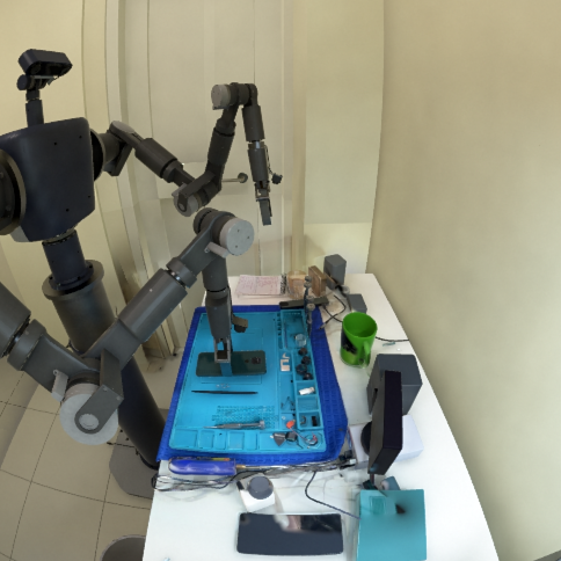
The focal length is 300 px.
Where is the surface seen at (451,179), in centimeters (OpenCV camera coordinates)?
(36.5, -21.1, 54.5)

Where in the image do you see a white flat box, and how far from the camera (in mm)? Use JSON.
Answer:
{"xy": [359, 461], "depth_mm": 450}

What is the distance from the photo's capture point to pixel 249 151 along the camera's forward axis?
66.5cm

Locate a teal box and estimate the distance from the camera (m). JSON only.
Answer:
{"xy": [383, 538], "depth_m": 0.326}

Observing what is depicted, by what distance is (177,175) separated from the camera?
828 mm

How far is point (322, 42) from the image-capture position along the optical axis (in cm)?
69.2

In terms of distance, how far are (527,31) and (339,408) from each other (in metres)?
0.778

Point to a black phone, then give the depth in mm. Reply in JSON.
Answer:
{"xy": [283, 531], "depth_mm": 365}

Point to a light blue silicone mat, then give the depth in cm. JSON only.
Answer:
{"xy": [215, 415], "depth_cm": 57.4}

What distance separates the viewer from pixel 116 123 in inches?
30.90

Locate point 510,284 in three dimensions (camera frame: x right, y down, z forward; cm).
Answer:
(38.8, 1.2, 40.7)

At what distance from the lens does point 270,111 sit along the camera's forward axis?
1132 millimetres

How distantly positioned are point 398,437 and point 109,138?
1016 mm

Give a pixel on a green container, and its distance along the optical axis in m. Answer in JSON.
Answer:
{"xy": [359, 348], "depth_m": 0.658}

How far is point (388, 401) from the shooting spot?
426 mm

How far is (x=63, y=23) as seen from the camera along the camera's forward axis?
688 millimetres

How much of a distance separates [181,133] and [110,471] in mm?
1565

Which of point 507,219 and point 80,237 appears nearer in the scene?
point 507,219

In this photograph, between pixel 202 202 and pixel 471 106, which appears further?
pixel 202 202

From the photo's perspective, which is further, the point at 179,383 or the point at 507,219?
the point at 179,383

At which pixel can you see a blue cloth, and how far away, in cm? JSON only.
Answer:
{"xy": [334, 416], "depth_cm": 57.1}

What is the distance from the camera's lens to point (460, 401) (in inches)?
21.40

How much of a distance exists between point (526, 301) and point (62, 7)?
5.852 feet
